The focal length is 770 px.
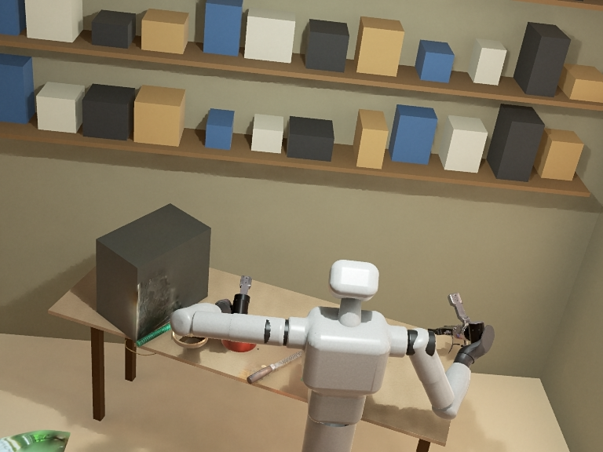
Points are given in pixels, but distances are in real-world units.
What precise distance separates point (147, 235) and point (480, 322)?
1.304 metres

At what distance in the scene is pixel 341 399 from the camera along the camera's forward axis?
2481 mm

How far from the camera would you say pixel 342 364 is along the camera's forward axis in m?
2.373

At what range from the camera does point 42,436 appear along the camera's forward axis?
127.15 inches

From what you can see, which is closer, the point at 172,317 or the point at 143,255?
the point at 172,317

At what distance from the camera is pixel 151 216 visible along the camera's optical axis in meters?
3.120

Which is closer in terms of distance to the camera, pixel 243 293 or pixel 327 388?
pixel 327 388

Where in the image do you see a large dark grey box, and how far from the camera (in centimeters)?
(169, 272), 297.7 centimeters

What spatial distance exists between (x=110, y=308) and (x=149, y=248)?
309mm

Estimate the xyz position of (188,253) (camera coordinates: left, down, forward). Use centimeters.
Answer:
(44.7, 11.0, 303.2)

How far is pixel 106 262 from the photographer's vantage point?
293.1cm

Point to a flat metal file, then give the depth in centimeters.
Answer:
[268, 368], 287.9 centimeters

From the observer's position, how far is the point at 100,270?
2.975 meters

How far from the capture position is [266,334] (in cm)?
240.1

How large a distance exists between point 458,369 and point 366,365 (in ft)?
1.468

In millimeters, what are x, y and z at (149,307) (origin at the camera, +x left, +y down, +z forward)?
(582, 311, 2949)

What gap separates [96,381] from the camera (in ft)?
11.454

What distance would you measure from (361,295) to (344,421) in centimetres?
47.7

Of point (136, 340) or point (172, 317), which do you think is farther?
point (136, 340)
